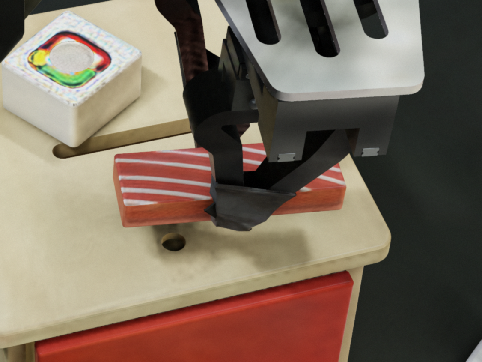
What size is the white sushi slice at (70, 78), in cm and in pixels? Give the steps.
Physical size ≈ 4.5 cm
Edge pixels: (17, 47), (123, 109)
Size in the image = √((123 − 17)² + (109 − 47)²) = 123 px
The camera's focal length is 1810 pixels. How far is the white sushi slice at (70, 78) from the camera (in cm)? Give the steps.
Depth = focal length × physical size / size in the image = 1810 × 4.5 / 123 = 66.2 cm
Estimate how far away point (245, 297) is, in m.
0.629
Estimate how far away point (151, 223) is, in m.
0.597
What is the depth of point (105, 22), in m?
0.699
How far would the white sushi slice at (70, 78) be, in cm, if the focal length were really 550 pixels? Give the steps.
Depth = focal length × physical size / size in the image = 550 × 4.5 / 123 = 20.1 cm
